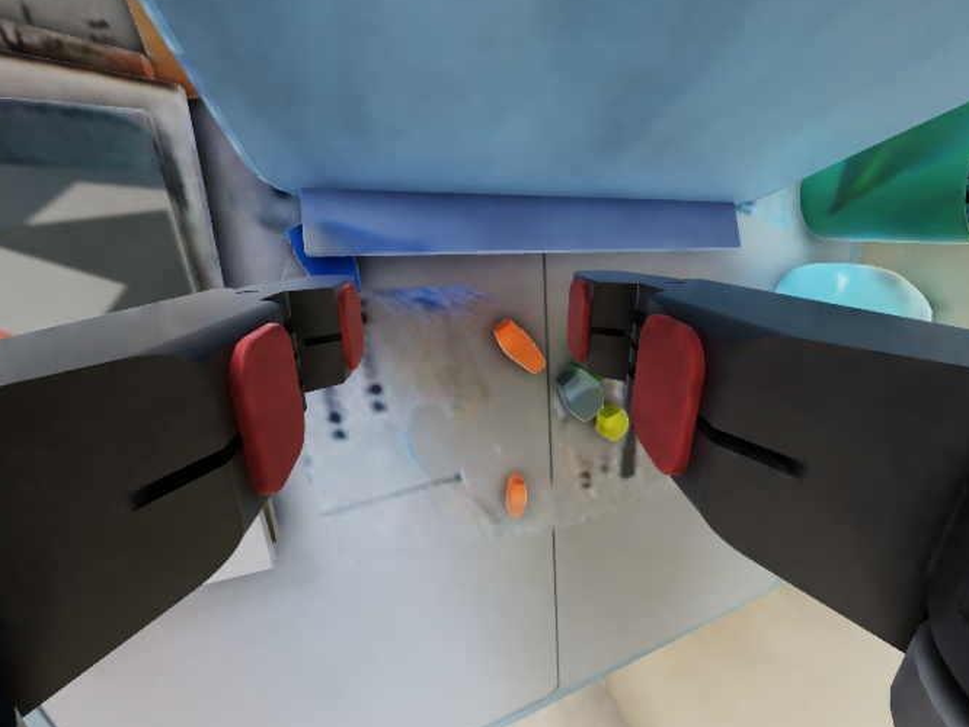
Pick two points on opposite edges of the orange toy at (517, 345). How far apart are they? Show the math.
True size ≈ 4.4 cm
Endpoints: (496, 324), (541, 369)
Size in pixels = √((541 − 496)² + (369 − 324)²) = 64 px
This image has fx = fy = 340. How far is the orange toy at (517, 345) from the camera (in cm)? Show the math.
Depth = focal length × true size / size in pixels = 340 × 4.4 / 64 = 23.4 cm
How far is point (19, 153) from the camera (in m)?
0.13
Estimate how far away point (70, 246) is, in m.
0.14
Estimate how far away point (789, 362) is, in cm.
5.2
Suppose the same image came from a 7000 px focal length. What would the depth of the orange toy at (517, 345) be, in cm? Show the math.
Depth = focal length × true size / size in pixels = 7000 × 4.4 / 64 = 481.3 cm
